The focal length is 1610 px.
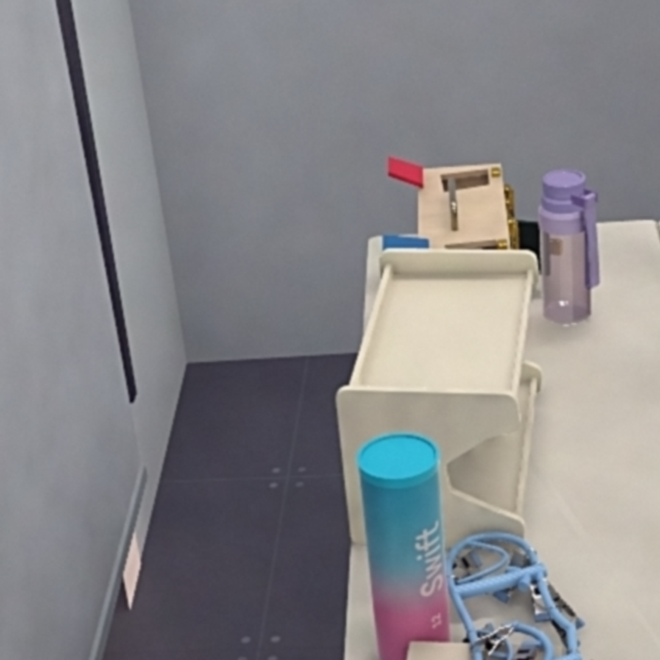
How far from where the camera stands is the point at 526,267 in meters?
1.771

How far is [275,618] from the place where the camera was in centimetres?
268.3

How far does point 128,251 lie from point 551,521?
1.466 meters

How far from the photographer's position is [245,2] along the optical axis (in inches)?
121.15

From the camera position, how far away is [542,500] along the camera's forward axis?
65.76 inches

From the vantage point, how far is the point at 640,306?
79.14 inches

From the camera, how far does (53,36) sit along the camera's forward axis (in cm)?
226.7

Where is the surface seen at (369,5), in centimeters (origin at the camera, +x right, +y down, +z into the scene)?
(7.4, -61.3, 307.0)

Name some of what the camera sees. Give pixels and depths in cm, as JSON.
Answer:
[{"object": "clear purple water bottle", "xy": [574, 303], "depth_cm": 196.8}, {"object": "blue pink tall cylinder", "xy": [414, 551], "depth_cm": 137.2}]

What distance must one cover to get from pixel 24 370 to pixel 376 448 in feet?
2.472

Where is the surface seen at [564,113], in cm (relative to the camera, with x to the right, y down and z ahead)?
(45.6, -42.2, 315.7)

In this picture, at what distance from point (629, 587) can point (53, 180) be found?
1056mm

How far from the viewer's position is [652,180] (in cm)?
321.8

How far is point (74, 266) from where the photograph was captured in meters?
2.299

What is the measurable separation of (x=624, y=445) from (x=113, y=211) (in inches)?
52.29
